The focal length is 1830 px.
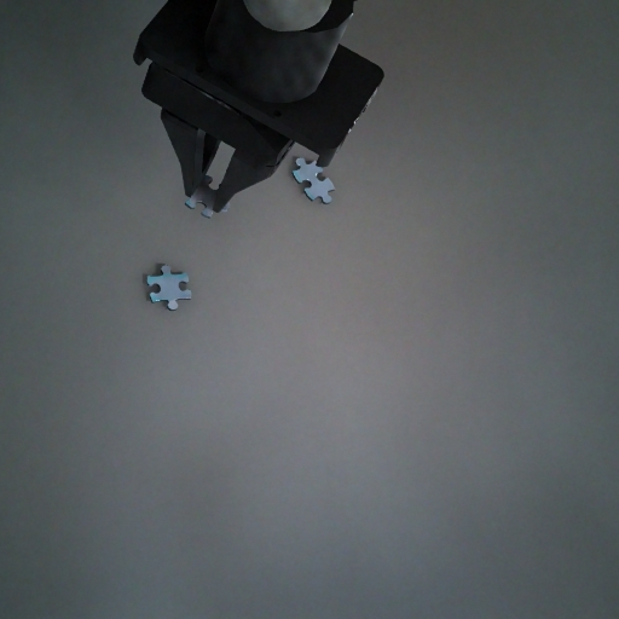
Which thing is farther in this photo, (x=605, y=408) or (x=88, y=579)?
(x=605, y=408)

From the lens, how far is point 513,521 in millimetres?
909

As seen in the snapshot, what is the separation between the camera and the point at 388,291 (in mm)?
950

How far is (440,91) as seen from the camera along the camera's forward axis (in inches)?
39.83

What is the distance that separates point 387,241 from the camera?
3.158 feet

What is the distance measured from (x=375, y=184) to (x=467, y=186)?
0.052 m

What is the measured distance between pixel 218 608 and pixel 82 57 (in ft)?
1.006

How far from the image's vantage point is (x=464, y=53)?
1.026 m

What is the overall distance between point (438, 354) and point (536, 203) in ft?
0.369

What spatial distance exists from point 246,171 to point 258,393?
0.126m

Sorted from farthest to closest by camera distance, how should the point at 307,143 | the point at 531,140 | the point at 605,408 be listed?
the point at 531,140, the point at 605,408, the point at 307,143

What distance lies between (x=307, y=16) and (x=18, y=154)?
225 millimetres

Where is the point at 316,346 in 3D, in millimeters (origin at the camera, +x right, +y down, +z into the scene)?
(3, 19, 927)

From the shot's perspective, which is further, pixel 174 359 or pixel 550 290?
pixel 550 290

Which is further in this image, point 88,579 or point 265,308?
point 265,308

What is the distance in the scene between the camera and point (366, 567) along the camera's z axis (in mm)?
882

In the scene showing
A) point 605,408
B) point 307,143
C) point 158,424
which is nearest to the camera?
point 307,143

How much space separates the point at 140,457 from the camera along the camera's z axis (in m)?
0.880

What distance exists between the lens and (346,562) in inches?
34.66

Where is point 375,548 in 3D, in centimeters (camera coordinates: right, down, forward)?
(3.2, 11.6, 88.7)

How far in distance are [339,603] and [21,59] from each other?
1.085 ft

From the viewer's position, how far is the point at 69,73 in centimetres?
96.3

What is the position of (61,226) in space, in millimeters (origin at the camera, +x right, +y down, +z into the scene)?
(-126, -42, 924)
